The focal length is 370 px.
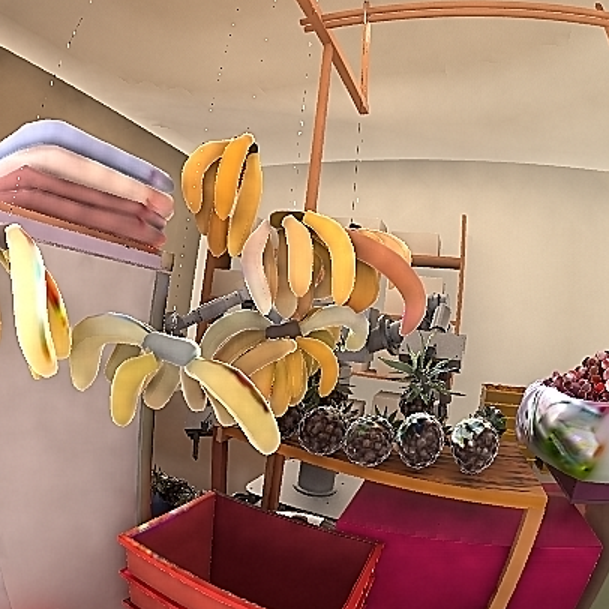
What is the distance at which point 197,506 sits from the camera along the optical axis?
2.067ft

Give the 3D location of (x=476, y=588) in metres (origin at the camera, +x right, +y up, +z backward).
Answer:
(0.316, -0.519, -0.495)

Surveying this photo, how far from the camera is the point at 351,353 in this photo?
4.612ft

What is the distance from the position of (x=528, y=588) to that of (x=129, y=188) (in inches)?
37.38

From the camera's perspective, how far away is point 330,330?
0.662 m

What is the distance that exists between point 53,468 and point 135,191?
40.9cm

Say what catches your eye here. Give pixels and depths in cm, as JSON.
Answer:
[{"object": "cream folded cloth", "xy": [72, 164], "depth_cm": 38.2}]

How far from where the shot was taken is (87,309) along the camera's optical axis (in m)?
0.441

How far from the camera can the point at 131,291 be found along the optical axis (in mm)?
512

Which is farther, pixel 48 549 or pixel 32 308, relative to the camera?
pixel 48 549

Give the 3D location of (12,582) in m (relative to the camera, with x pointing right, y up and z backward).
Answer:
(-0.389, -0.390, -0.297)

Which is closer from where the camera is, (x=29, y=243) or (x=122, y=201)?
(x=29, y=243)

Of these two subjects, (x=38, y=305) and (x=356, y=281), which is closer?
(x=38, y=305)

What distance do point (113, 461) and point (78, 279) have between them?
0.284 metres

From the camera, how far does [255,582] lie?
25.02 inches

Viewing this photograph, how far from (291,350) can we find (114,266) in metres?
0.281

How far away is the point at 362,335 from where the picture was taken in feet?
2.090

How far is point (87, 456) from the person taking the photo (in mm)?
446
